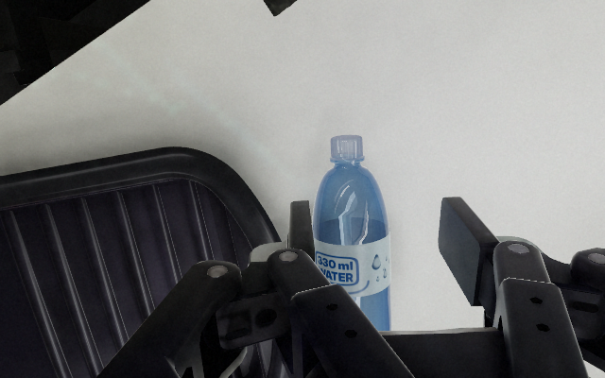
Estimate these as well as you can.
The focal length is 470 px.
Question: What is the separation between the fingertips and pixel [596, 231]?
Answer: 14.2 cm

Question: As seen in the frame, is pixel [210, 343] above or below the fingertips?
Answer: below

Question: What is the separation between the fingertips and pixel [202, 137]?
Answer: 9.5 cm

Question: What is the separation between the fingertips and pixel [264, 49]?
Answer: 9.4 cm

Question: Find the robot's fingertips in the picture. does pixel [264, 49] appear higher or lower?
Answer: higher

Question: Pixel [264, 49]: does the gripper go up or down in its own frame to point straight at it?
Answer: up

